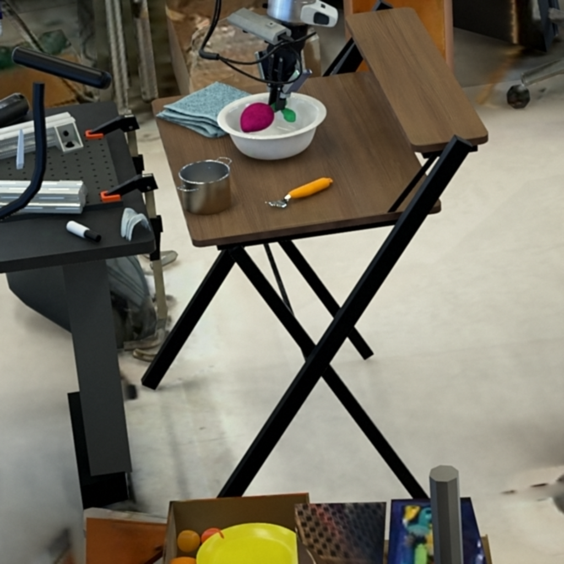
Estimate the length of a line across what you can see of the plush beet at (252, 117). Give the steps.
Physical span ≈ 6.4 cm
Edges: (240, 117), (274, 117)
Apparent span = 274 - 240 = 34 px
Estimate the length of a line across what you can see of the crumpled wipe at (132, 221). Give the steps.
Physical span ≈ 4.6 cm
Edges: (121, 227), (144, 216)
Apparent span = √((144 - 121)² + (227 - 216)²) = 25 px
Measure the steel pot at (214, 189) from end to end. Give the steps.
Physical span ≈ 9.5 cm
Edges: (179, 186), (230, 186)
Apparent span = 230 - 179 = 51 px
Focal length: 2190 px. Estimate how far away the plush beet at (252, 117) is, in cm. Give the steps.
Depth = focal length · physical span / apparent span = 2190 · 6.4 / 34 = 412.2 cm
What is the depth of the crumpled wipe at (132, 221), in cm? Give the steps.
Depth = focal length · physical span / apparent span = 2190 · 4.6 / 25 = 403.0 cm
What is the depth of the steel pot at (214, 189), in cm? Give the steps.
Depth = focal length · physical span / apparent span = 2190 · 9.5 / 51 = 407.9 cm
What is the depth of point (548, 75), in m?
5.85
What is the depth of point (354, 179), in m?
4.03
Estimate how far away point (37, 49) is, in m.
5.80
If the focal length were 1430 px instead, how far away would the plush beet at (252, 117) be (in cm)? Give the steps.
Depth = focal length · physical span / apparent span = 1430 · 6.4 / 34 = 269.2 cm
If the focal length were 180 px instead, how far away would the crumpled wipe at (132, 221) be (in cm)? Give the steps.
Depth = focal length · physical span / apparent span = 180 · 4.6 / 25 = 33.1 cm
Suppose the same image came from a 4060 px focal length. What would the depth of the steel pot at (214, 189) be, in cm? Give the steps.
Depth = focal length · physical span / apparent span = 4060 · 9.5 / 51 = 756.3 cm
